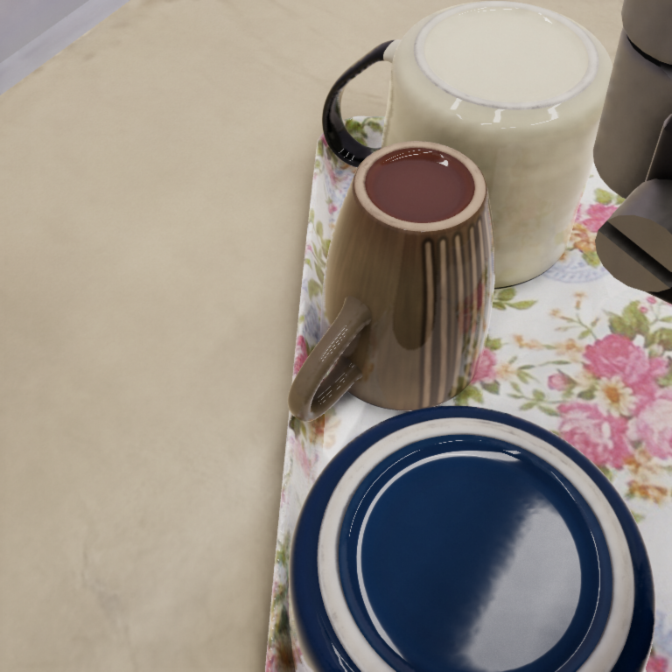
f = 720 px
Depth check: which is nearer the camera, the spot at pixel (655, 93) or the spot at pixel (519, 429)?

spot at pixel (655, 93)

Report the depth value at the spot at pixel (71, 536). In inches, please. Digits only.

10.1

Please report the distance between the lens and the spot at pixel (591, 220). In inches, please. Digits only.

13.4

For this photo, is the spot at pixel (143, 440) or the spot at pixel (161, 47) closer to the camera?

spot at pixel (143, 440)

